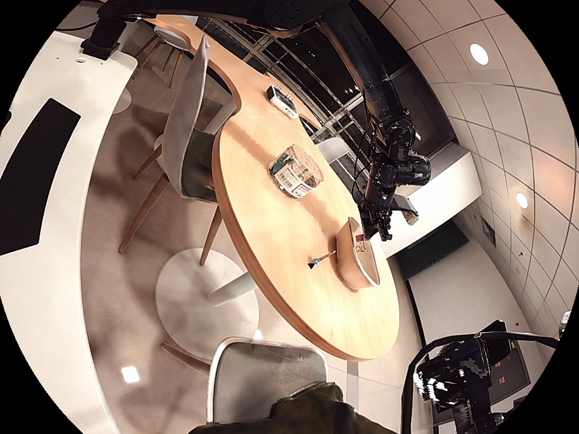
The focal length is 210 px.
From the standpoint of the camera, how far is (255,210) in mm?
301

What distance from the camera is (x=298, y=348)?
577 mm

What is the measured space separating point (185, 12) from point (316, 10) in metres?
0.190

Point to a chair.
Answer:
(269, 376)

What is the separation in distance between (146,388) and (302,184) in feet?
2.991

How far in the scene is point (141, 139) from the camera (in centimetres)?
106.7

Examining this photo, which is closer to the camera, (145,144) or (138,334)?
(138,334)

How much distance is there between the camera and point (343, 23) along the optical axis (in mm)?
178

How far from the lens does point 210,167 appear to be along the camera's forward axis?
2.434ft

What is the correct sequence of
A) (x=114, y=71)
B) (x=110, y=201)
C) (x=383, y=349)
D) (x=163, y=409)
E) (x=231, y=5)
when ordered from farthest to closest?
(x=110, y=201) > (x=163, y=409) > (x=383, y=349) > (x=114, y=71) > (x=231, y=5)

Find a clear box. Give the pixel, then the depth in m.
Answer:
(286,168), 0.376 m

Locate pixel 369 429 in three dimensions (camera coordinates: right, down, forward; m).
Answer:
(0.215, 0.569, 0.307)

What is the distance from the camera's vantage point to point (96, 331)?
1.426 ft

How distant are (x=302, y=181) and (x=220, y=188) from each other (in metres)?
0.159

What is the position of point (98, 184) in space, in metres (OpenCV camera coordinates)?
(-0.964, -0.162, 0.710)

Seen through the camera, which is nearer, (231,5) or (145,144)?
(231,5)

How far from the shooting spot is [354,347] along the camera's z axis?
0.289m

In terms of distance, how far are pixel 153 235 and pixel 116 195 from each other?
30.1 centimetres

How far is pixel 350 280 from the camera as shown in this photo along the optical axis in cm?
38.1
